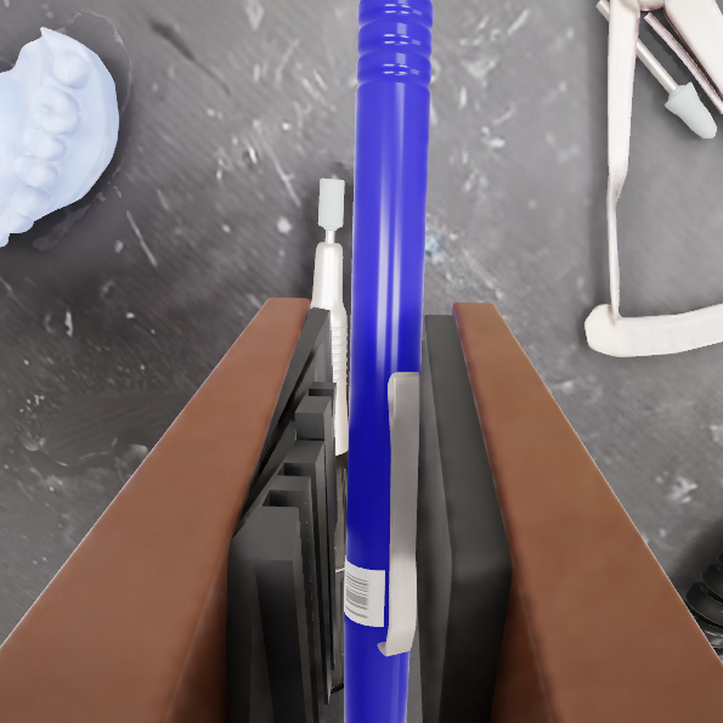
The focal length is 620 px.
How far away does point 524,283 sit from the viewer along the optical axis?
0.539ft

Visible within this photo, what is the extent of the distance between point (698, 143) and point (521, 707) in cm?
15.5

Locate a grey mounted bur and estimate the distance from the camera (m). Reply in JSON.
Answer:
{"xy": [329, 191], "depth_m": 0.157}

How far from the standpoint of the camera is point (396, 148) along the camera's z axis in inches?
2.47

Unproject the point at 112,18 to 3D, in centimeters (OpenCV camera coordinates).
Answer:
(-6.5, -9.0, 17.0)

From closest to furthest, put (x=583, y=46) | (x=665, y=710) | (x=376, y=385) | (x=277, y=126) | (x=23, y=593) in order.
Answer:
1. (x=665, y=710)
2. (x=376, y=385)
3. (x=583, y=46)
4. (x=277, y=126)
5. (x=23, y=593)

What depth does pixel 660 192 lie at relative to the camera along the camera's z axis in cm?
15.1

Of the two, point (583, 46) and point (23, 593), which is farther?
point (23, 593)

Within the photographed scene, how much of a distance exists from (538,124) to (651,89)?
0.027 meters

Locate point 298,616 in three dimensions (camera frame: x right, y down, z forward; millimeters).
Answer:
(-3, 14, 34)

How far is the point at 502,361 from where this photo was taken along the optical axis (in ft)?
0.163

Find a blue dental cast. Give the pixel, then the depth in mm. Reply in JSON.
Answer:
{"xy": [33, 129], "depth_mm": 161}

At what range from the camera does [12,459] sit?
22.2cm

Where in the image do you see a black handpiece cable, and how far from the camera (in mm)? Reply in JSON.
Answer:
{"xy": [709, 609], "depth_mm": 163}

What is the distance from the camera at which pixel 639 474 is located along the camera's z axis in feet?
0.563

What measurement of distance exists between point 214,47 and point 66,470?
145 millimetres

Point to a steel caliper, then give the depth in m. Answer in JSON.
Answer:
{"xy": [698, 13], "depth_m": 0.135}

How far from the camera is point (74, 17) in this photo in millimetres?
172

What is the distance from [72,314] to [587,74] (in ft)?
0.534

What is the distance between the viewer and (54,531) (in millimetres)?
227

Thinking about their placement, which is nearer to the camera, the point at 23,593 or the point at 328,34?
the point at 328,34
